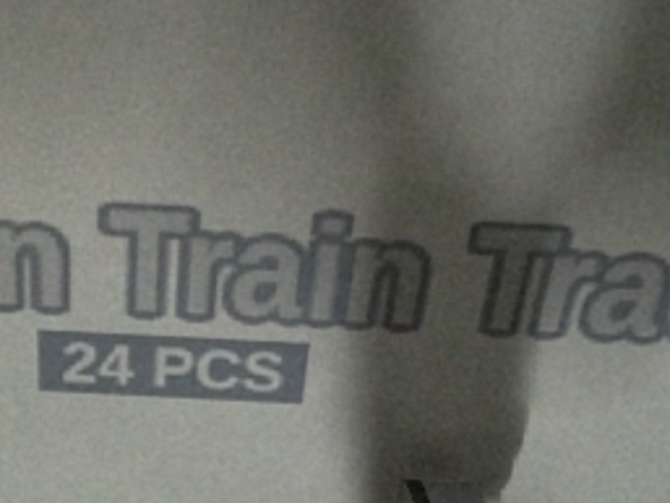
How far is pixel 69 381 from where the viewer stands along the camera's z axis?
0.145m

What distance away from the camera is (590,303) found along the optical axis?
142 millimetres

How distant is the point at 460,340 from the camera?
144mm

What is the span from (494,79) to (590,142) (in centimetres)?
1.0

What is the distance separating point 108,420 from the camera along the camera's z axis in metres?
0.148

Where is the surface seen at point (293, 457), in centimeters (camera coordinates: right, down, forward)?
(-0.4, 2.0, 15.3)

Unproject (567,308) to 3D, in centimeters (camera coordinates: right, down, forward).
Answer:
(2.1, 0.5, 14.2)

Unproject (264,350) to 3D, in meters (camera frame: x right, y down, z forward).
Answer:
(-0.007, 0.009, 0.144)

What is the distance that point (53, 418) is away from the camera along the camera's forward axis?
0.485ft

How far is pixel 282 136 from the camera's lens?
5.08 inches

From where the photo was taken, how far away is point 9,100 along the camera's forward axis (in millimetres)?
125

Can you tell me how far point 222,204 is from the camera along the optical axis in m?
0.133

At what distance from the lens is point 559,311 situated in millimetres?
143
